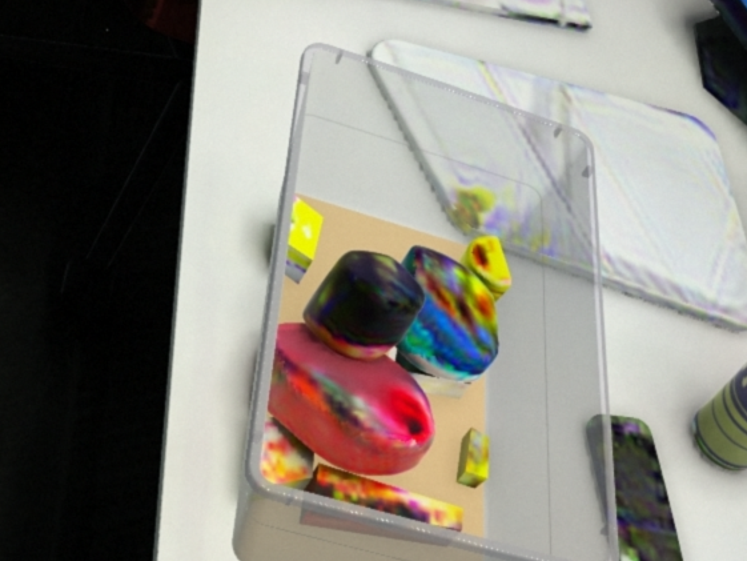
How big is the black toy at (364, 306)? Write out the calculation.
Actual span: about 6.7 cm
Opposite edges: (332, 351), (397, 261)
Apparent span = sqrt((397 - 332)^2 + (351 - 261)^2) = 111 px
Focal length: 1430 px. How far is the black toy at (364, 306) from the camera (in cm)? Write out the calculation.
Depth = focal length * actual span / apparent span = 1430 * 6.7 / 111 = 86.3 cm
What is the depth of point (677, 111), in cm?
118.5
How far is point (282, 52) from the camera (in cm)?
105.3
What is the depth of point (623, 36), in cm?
122.2
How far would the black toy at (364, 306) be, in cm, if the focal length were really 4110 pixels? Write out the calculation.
Depth = focal length * actual span / apparent span = 4110 * 6.7 / 111 = 248.1 cm
